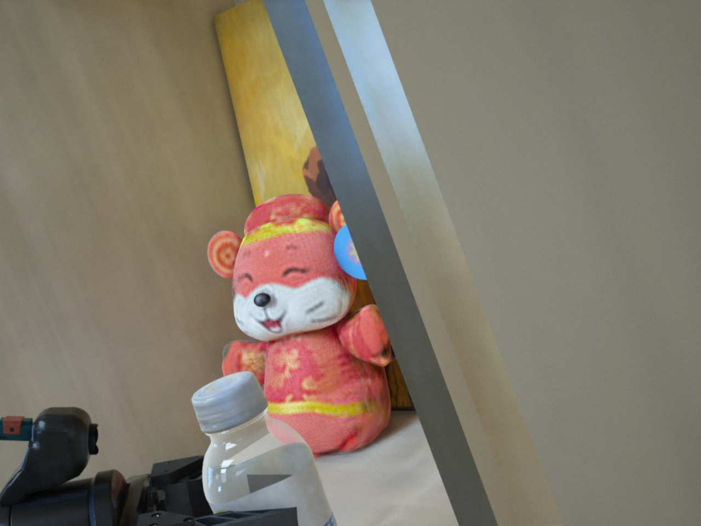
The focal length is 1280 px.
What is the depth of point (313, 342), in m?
1.098
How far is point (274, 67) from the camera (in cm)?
119.5
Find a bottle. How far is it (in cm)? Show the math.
Location: (259, 475)
Edge pixels: (207, 500), (315, 461)
Size in the image = sqrt((315 - 207)**2 + (500 - 461)**2) = 115 px
Actual size ~ 6.4 cm
Depth = focal length * actual size / size in the image = 1280 * 6.4 / 115 = 71.2 cm
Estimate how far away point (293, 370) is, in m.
1.100
